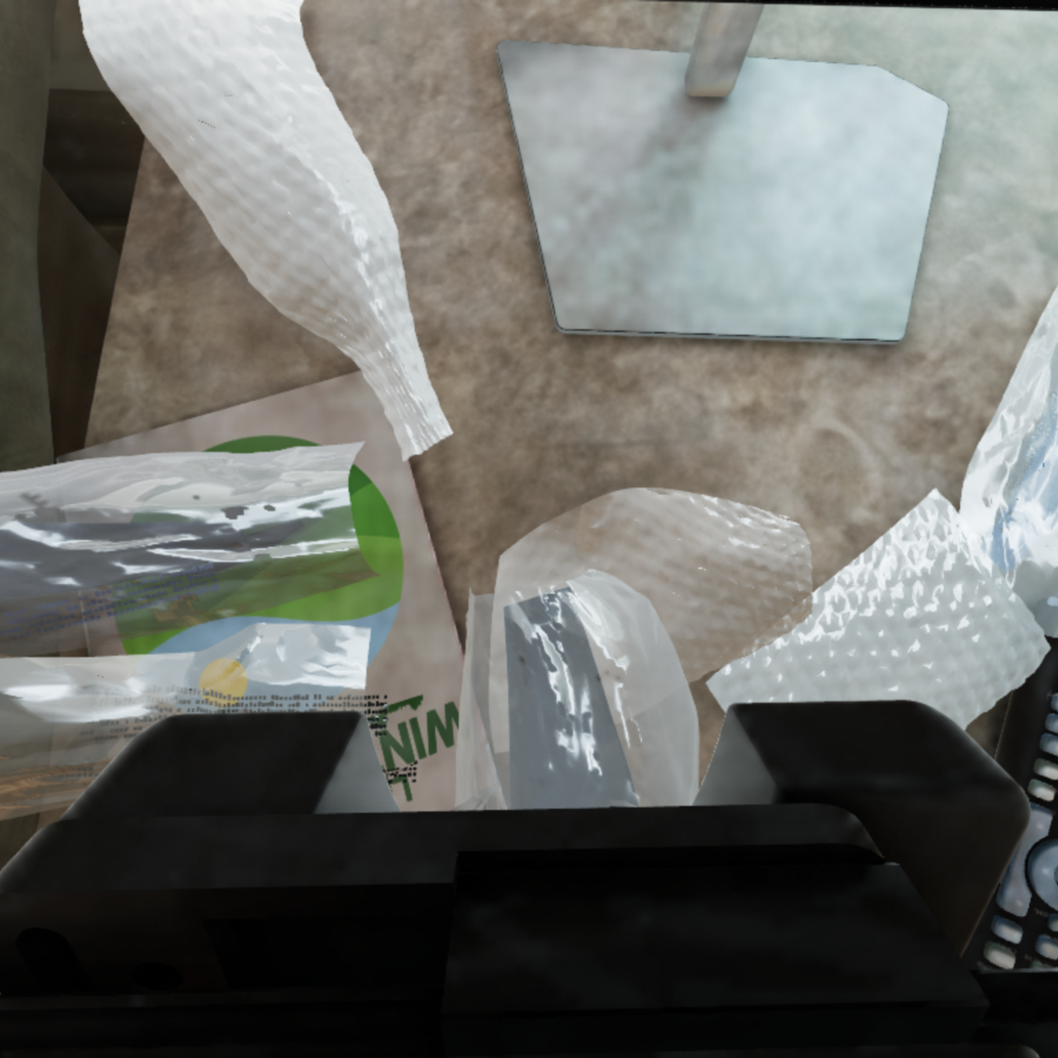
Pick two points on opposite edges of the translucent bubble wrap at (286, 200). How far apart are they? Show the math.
Actual size ≈ 7.7 cm
Opposite edges: (224, 246), (360, 148)
Size in the image = √((360 − 224)² + (246 − 148)²) = 168 px
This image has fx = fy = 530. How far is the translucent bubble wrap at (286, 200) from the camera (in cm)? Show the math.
Depth = focal length × actual size / size in the image = 530 × 7.7 / 168 = 24.3 cm
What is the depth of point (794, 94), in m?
0.28
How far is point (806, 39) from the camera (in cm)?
28.8
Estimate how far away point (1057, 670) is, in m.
0.21
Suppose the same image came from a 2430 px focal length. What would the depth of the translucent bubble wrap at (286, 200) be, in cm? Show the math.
Depth = focal length × actual size / size in the image = 2430 × 7.7 / 168 = 111.4 cm
